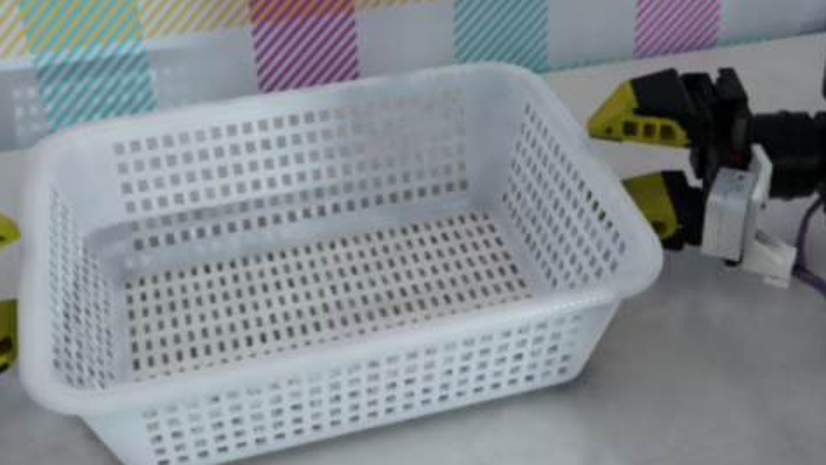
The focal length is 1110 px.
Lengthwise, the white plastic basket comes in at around 13.9 inches.
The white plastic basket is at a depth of 23.2 inches.
